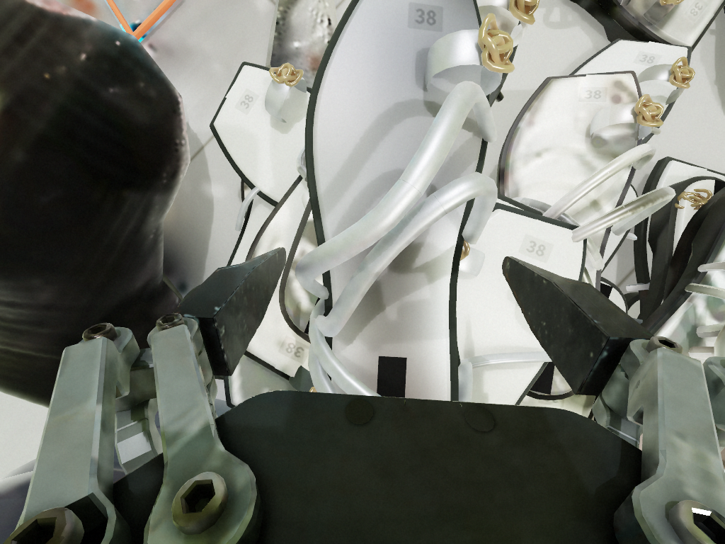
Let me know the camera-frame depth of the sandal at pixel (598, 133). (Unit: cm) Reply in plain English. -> Depth: 22.2 cm.
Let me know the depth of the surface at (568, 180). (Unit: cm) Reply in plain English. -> The camera is 22.3 cm from the surface at (568, 180).
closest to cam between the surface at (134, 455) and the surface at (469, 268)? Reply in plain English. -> The surface at (134, 455) is closer to the camera.
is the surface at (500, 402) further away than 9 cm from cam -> Yes.
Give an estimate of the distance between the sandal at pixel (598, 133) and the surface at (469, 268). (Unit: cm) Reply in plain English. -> Approximately 16.6 cm.
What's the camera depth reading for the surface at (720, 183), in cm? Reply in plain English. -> 23.7 cm.
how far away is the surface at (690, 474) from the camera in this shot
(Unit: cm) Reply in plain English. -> Approximately 3.5 cm.
